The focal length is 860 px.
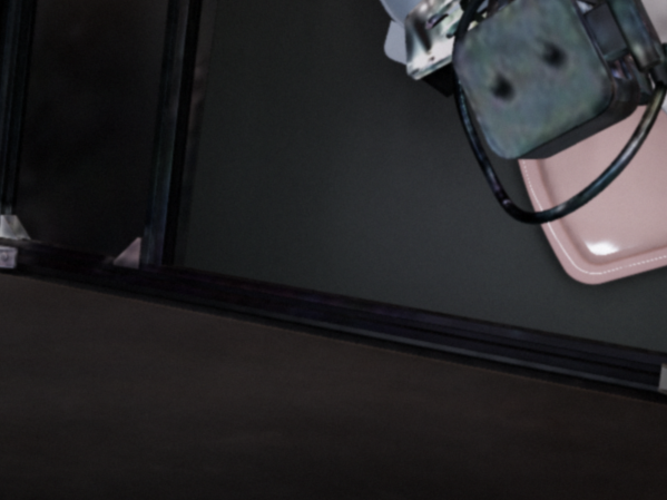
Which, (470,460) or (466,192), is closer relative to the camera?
(470,460)

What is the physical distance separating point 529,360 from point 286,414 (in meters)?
0.236

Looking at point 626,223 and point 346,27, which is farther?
point 346,27

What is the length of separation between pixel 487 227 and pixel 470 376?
0.118 m

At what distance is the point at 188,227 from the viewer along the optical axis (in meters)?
0.698

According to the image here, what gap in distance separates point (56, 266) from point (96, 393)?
1.183 feet

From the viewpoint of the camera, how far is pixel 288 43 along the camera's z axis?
0.661 m

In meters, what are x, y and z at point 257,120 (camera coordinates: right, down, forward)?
(-0.060, -0.101, 0.672)

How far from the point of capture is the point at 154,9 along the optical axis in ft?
2.321

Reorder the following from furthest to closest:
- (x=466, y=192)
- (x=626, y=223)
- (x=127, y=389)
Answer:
(x=466, y=192)
(x=626, y=223)
(x=127, y=389)

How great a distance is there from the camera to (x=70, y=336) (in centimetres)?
50.9

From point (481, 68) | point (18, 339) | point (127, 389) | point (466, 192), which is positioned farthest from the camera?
point (466, 192)

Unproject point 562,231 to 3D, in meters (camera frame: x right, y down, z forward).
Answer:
(0.151, -0.013, 0.573)

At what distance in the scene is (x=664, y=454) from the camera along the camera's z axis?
41.6 centimetres

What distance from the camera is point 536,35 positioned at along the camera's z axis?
27.3 cm

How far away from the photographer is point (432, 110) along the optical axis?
2.032 feet

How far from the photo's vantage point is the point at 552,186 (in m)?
0.585

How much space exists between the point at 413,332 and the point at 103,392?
268 millimetres

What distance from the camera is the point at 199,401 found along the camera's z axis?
404mm

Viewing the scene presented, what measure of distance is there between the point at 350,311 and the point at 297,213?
0.287ft

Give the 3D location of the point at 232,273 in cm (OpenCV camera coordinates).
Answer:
(-8.1, 1.9, 68.4)

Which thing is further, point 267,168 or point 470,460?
point 267,168

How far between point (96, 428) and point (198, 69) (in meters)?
0.410
